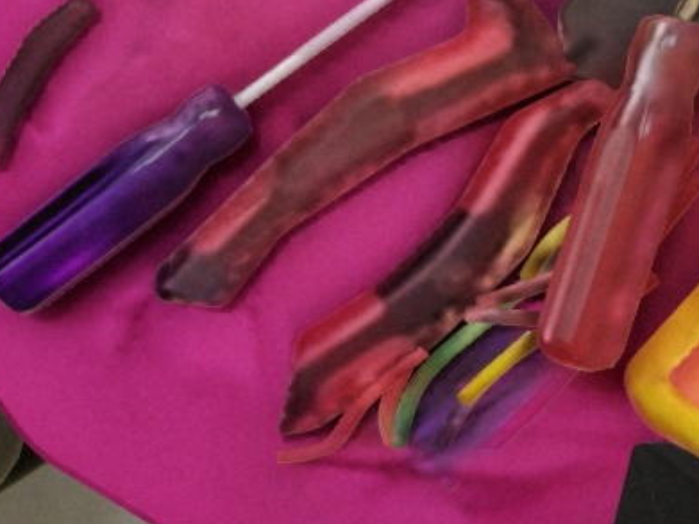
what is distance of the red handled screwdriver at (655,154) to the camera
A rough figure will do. About 29 cm.
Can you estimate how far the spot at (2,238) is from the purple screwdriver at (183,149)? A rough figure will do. About 5 cm.
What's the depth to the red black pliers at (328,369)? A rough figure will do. About 33 cm.
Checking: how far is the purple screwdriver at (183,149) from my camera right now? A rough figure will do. About 32 cm.
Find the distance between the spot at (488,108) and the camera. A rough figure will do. About 32 cm.
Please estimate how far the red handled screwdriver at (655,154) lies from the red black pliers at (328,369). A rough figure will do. About 9 cm.
